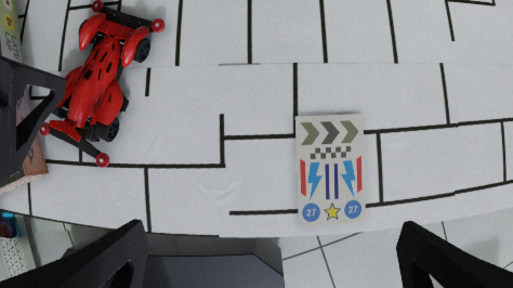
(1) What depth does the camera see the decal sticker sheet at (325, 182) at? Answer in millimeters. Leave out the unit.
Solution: 279
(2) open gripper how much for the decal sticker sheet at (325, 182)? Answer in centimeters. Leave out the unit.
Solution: 6.1
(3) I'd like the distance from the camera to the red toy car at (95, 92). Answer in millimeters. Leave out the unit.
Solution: 269
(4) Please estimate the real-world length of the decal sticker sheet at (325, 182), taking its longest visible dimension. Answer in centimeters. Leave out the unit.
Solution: 9.8
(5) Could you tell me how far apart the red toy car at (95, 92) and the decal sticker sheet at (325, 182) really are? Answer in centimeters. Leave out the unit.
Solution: 22.1
